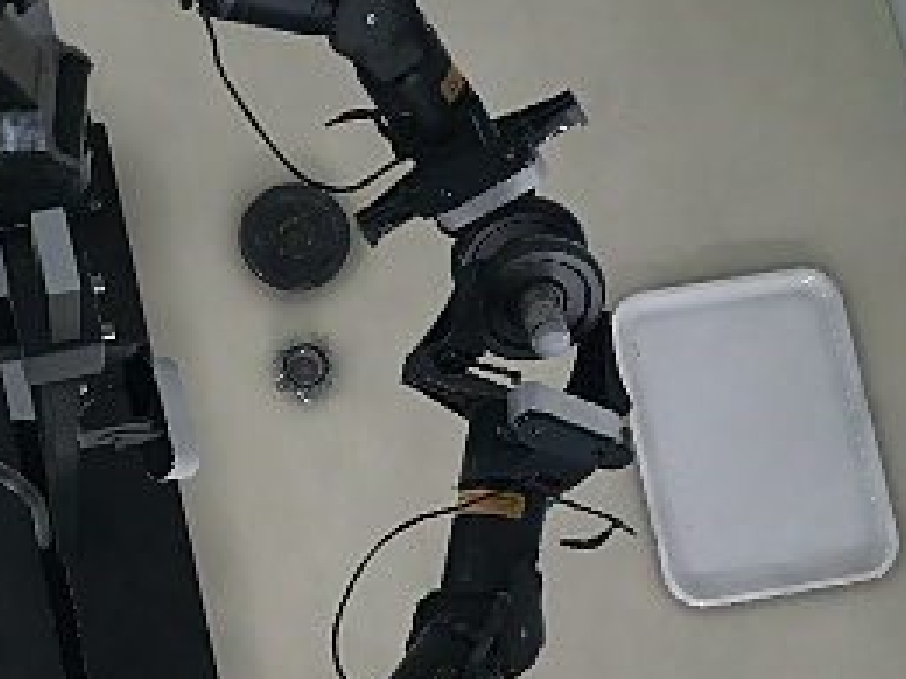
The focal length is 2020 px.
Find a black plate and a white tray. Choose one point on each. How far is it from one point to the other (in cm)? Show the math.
Black plate: at (302, 208), depth ≈ 166.7 cm
White tray: at (778, 491), depth ≈ 165.2 cm
Difference across the image ≈ 45.4 cm
Depth difference = 166.7 - 165.2 = 1.5 cm
Distance = √(difference across the image² + depth difference²) = √(45.4² + 1.5²) = 45.4 cm
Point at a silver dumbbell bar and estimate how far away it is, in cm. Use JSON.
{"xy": [554, 334], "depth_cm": 127.8}
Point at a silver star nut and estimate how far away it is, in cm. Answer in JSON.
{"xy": [302, 393], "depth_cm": 164.0}
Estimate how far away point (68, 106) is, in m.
1.478
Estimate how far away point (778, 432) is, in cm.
166.1
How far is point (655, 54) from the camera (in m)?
1.718
